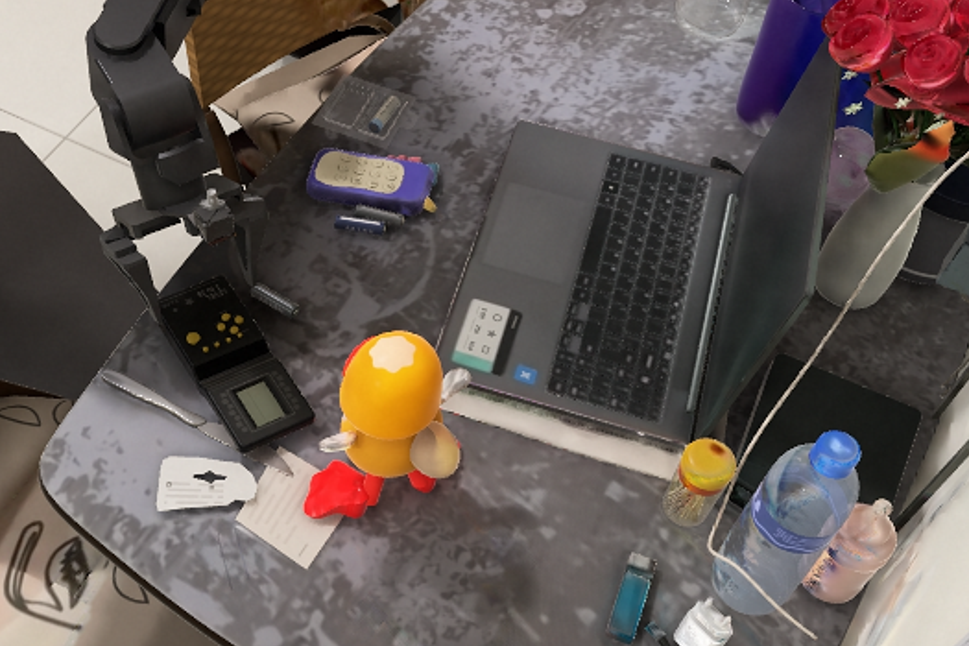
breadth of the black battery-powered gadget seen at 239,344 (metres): 0.077
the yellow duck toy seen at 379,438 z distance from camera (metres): 0.980
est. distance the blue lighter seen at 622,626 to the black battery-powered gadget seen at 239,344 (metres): 0.414
